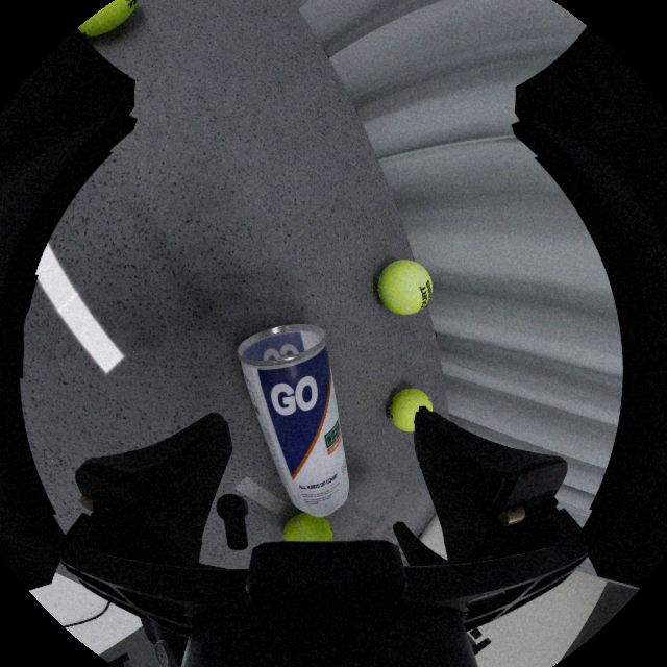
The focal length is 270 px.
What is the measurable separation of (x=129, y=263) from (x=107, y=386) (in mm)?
97

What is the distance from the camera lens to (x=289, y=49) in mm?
183

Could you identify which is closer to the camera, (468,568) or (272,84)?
(468,568)

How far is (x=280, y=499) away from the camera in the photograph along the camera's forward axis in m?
0.30

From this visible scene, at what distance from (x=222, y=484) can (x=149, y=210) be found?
26.8 cm

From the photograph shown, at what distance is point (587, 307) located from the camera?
24.5cm

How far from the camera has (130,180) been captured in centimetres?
14.4

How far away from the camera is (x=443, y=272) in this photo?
1.241ft

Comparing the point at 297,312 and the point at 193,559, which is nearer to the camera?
the point at 193,559

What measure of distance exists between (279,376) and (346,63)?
358 millimetres

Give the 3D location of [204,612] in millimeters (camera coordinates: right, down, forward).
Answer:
(-22, 48, 26)

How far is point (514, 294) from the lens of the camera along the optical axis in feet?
1.06

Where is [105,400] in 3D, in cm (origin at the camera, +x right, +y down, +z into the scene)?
(-18.1, 5.4, 16.1)

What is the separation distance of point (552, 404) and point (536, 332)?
161 mm

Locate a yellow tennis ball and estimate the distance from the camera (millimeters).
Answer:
[408, 288], 293 millimeters

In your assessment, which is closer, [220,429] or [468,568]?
[468,568]

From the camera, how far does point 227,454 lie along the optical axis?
111 millimetres

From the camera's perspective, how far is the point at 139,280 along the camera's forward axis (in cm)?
16.8

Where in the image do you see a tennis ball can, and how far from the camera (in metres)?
(291, 400), 0.199 metres
